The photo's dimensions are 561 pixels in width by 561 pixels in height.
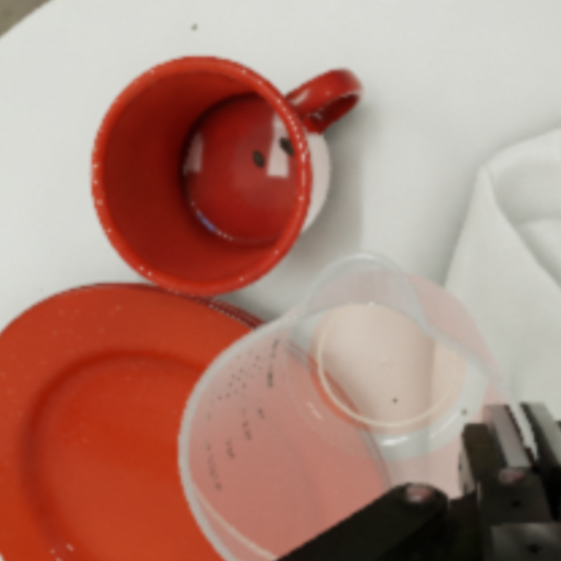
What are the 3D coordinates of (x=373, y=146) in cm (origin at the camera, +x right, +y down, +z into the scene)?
(4.4, -6.4, 30.7)

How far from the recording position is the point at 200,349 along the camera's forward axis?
12.55 inches

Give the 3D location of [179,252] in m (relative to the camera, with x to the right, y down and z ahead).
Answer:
(-0.045, -0.012, 0.287)

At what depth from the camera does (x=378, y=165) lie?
0.308m

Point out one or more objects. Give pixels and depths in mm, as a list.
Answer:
- red mug (144, 187): 292 mm

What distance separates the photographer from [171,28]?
319mm

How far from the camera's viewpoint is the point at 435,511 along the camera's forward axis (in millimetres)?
107

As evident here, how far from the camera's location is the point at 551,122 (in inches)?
11.20

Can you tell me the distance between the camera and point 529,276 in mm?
255

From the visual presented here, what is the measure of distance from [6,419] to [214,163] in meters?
0.193

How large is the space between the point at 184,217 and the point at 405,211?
0.108 meters

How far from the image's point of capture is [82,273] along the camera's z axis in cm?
35.8

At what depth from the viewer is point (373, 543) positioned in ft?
0.326
